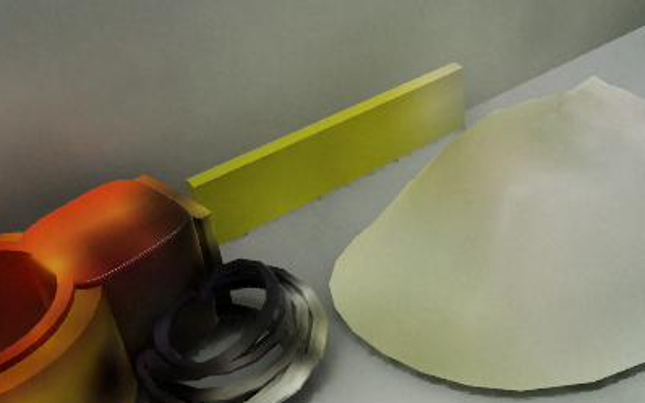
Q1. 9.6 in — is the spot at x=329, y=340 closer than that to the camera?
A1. No.

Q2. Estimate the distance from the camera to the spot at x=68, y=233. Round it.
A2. Somewhere near 13 in.

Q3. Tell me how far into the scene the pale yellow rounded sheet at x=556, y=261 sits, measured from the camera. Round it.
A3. I'd say 12 in.

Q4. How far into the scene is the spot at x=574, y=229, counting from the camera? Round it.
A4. About 12 in.

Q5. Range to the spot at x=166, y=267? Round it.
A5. Around 13 in.

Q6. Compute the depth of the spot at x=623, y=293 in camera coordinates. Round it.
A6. It's about 12 in away.

